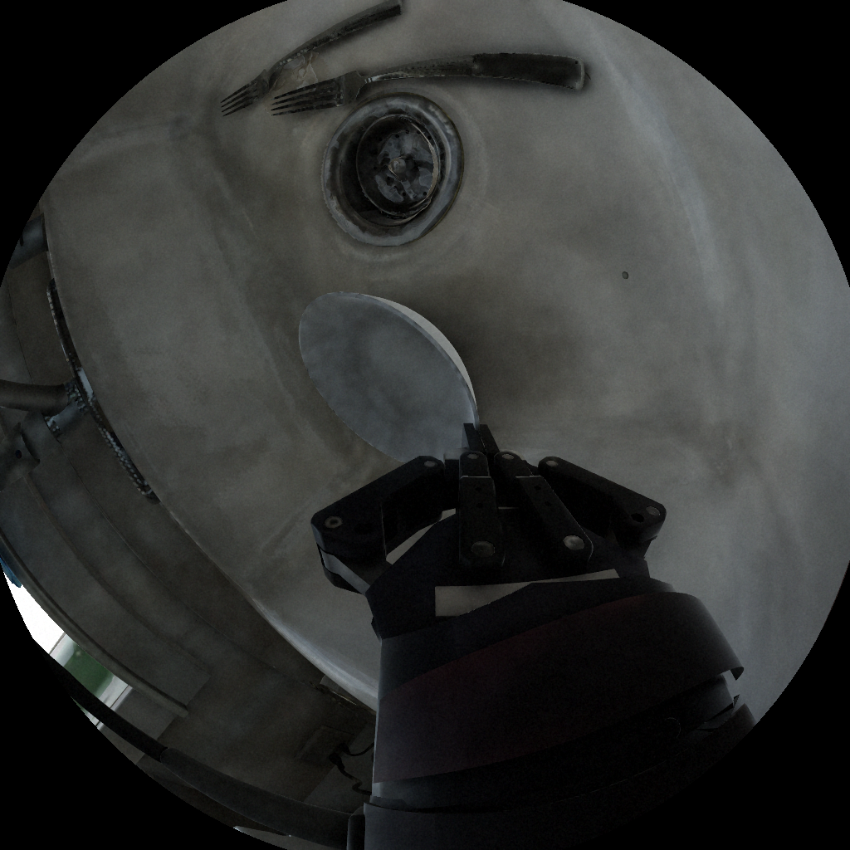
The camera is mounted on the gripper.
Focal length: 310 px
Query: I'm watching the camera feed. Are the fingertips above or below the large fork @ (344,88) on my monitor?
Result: below
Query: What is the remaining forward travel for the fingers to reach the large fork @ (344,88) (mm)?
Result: 32mm
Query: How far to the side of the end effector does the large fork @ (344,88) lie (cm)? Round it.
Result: left 8cm
